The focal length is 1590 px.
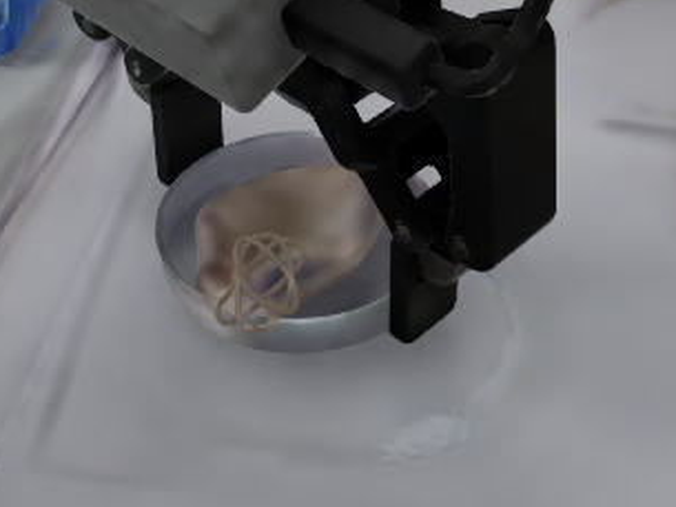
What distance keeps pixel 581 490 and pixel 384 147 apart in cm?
9.7

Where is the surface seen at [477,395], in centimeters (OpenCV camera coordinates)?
(3.6, 3.7, 41.5)

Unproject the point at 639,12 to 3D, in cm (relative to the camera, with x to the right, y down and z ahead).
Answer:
(10.3, -8.3, 54.1)

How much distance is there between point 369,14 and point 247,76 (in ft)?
0.075

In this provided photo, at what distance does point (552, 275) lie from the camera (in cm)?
44.7

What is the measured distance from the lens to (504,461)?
399 mm

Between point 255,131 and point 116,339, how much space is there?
0.095 meters

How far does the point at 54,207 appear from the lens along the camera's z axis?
18.51 inches

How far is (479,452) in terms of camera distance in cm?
40.1

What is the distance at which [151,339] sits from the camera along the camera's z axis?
0.429 m

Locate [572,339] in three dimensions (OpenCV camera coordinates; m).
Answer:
(0.063, 0.023, 0.429)

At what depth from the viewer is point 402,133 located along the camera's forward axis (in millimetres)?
386

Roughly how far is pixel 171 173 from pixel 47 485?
10.9 cm

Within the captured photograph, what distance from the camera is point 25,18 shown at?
1.771 feet

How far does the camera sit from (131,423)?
16.04 inches

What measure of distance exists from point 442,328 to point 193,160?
0.093 metres

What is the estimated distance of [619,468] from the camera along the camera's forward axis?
0.397 meters
